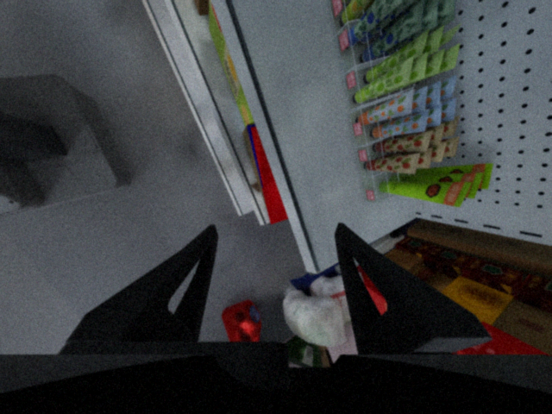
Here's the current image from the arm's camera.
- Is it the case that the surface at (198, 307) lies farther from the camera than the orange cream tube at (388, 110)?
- No
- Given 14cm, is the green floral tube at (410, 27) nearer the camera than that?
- No
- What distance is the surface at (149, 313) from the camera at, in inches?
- 2.6in
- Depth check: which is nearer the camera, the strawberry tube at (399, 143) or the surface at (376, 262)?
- The surface at (376, 262)
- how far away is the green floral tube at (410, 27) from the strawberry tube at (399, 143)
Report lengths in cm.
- 17.5cm
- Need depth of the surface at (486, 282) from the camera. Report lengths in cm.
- 124.8cm
